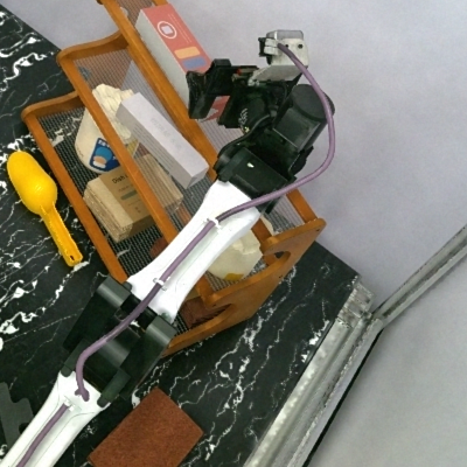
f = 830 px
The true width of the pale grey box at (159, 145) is 0.05 m.
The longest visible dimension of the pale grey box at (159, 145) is 0.17 m.
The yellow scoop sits 1.33 m from the camera.
